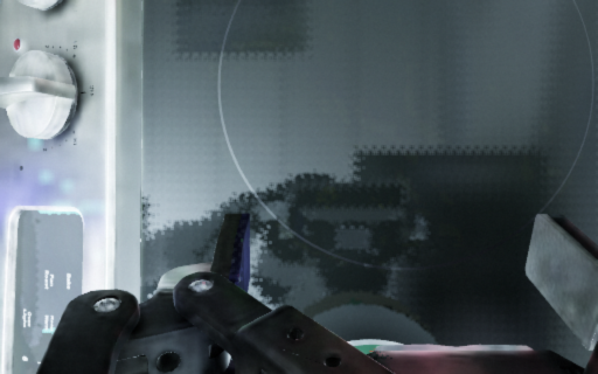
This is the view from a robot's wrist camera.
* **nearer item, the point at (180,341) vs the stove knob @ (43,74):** The point at (180,341).
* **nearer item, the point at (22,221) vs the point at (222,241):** The point at (222,241).
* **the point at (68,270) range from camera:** 0.32 m.
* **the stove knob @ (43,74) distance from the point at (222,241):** 0.22 m.
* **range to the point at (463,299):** 0.29 m.
